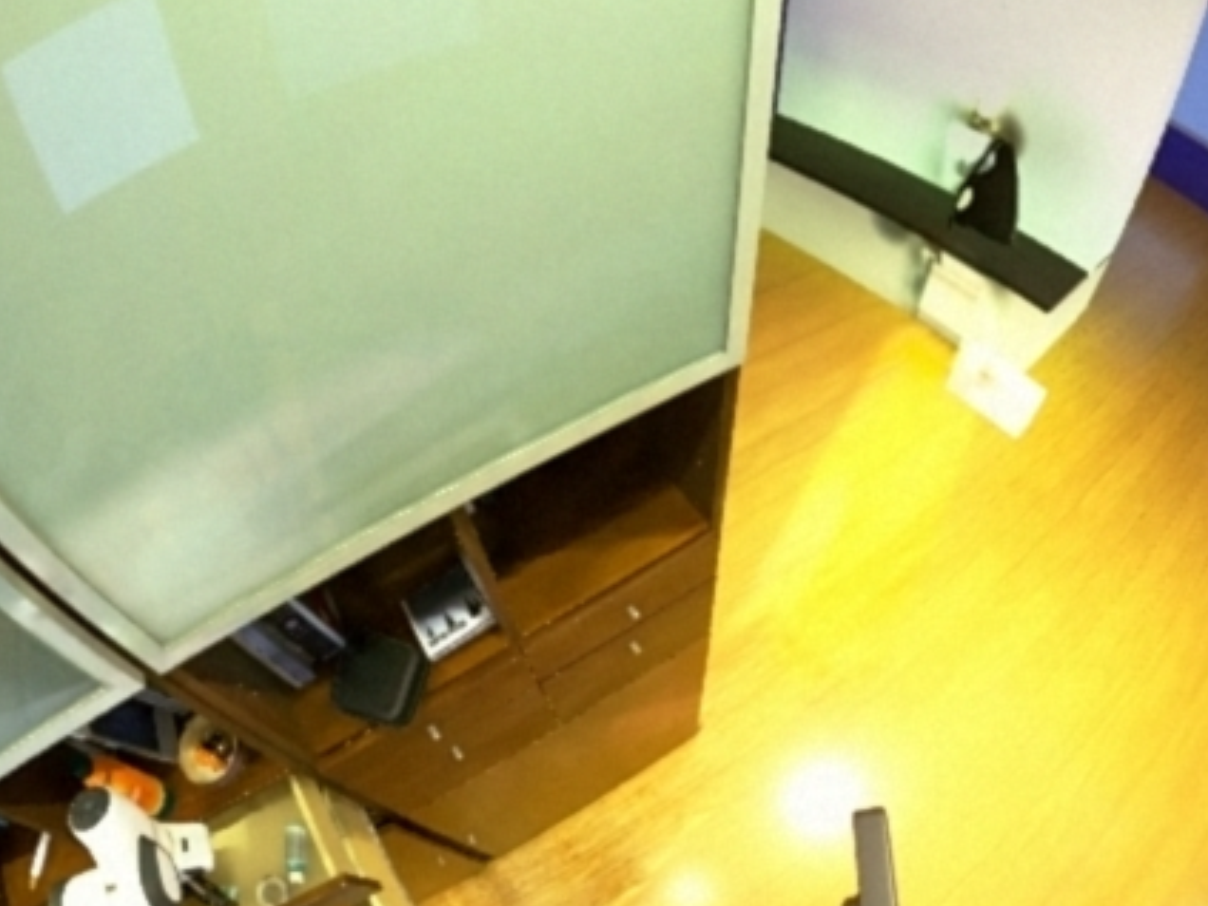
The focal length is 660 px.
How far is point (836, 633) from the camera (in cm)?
208.5
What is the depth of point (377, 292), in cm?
41.1
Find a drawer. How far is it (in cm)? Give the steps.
Location: (625, 668)
Endpoints: (549, 703), (714, 603)
Apparent span = sqrt((714 - 549)**2 + (703 - 603)**2) = 193 px
Physical span ~ 34.8 cm
Depth = focal length * physical span / apparent span = 660 * 34.8 / 193 = 119.0 cm
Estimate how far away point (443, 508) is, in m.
0.593
